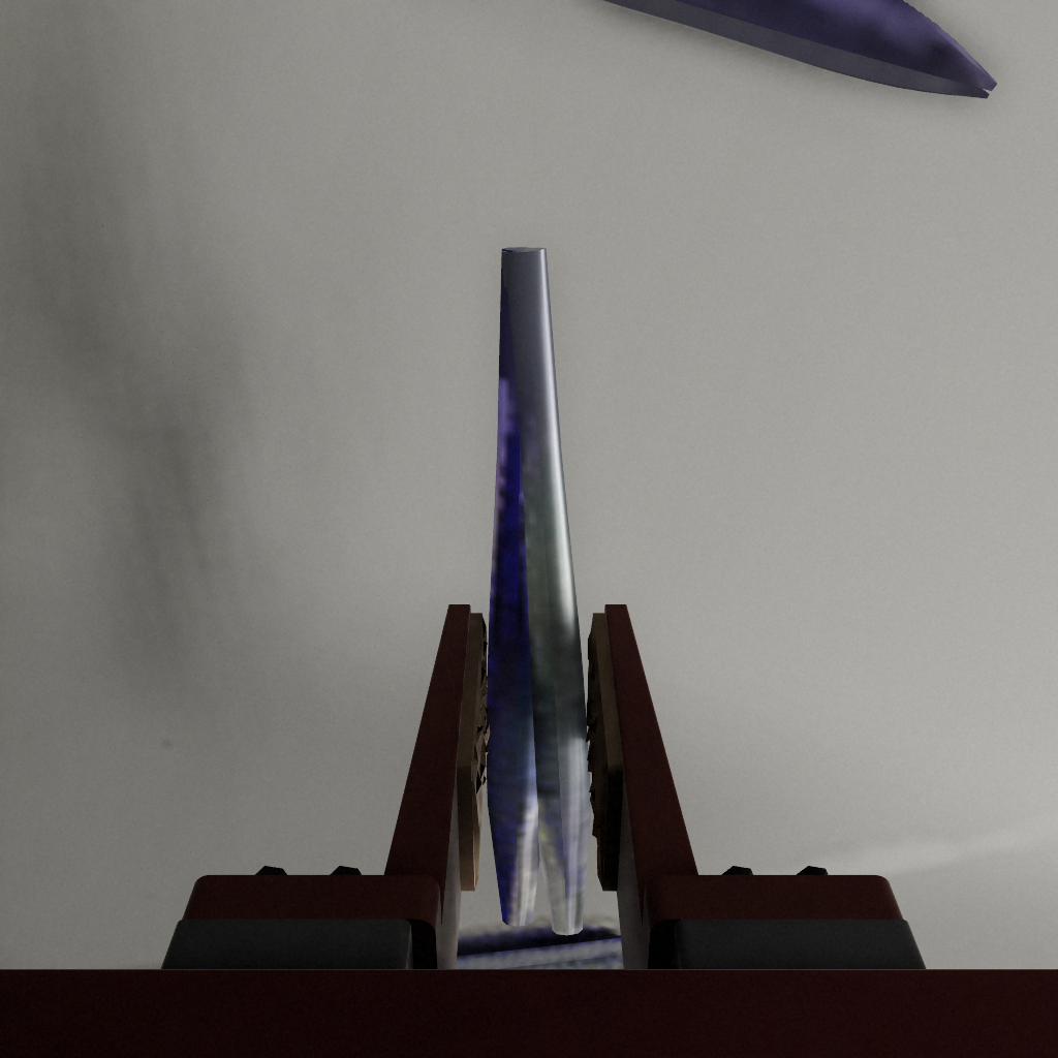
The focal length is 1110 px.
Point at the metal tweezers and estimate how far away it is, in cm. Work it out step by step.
Location: (529, 623)
Edge pixels: (489, 590), (575, 590)
Apparent size = 575 - 489 = 86 px
Actual size ≈ 1.3 cm
Distance = focal length · actual size / apparent size = 1110 · 1.3 / 86 = 16.8 cm
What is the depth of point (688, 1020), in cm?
9.7
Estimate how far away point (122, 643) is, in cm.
24.1
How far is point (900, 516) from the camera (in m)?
0.228
